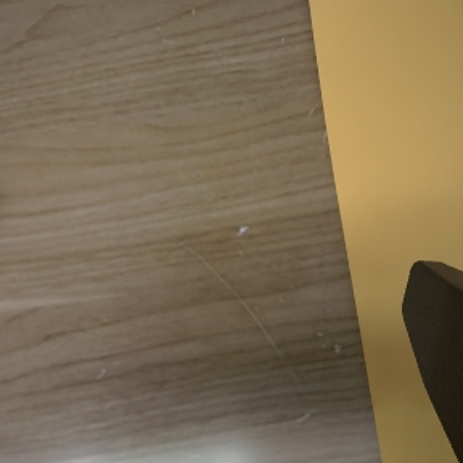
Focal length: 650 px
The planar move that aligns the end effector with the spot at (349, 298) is 8.9 cm right and 10.7 cm down.
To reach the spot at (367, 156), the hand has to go right.
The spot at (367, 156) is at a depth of 33.2 cm.
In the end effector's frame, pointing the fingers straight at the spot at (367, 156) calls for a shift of 10.2 cm right and 4.9 cm down.
